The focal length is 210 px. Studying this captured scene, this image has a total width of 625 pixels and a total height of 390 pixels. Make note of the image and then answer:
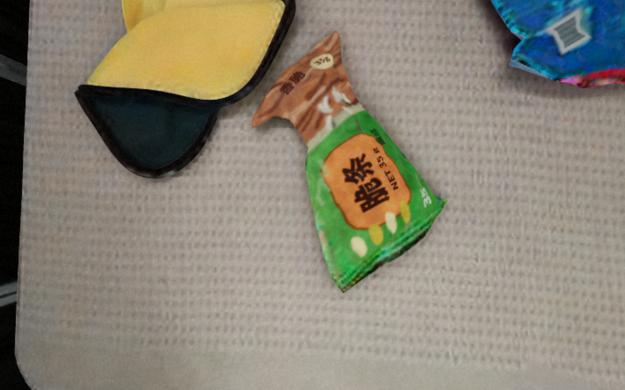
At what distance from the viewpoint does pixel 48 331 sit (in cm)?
21.5

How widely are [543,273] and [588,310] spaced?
0.171 ft

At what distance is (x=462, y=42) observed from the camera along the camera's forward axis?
0.637 feet

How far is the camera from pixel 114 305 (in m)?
0.211

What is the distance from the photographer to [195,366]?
0.681ft

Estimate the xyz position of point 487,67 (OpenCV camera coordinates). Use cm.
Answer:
(16.6, -12.1, 19.3)

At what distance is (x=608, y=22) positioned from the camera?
0.159 metres

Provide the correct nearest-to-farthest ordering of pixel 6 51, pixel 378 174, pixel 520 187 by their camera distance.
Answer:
pixel 378 174 < pixel 520 187 < pixel 6 51

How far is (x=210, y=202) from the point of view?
206mm

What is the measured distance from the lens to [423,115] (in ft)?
0.643

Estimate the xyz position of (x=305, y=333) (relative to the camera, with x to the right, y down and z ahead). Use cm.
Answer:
(-0.5, 13.1, 20.2)

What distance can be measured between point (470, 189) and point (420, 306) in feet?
0.394

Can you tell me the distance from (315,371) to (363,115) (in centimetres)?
24.2

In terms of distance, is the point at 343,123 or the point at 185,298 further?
the point at 185,298

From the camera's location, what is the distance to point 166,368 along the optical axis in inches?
8.22

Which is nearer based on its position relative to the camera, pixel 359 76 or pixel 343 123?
pixel 343 123

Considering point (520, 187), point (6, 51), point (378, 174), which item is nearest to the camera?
point (378, 174)

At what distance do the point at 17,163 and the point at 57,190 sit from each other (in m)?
0.529

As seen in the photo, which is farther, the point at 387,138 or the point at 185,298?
the point at 185,298

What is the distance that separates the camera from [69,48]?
21.3 cm

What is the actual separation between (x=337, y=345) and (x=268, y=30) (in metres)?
0.295

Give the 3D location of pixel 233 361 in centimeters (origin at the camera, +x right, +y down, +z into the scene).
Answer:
(-7.5, 15.9, 20.6)

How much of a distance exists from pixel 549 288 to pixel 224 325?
1.010 feet
